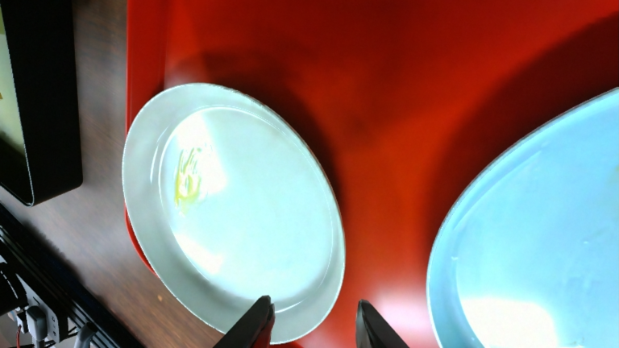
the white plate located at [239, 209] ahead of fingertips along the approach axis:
89 millimeters
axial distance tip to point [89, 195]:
172 millimeters
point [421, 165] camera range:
124 millimeters
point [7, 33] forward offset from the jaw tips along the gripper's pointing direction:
113 millimeters
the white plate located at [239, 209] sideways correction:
57 millimeters to the left
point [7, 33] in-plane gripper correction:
221 millimeters to the left; 121 millimeters up
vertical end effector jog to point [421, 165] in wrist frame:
43 millimeters up
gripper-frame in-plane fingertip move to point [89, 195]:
257 millimeters to the left; 26 millimeters down
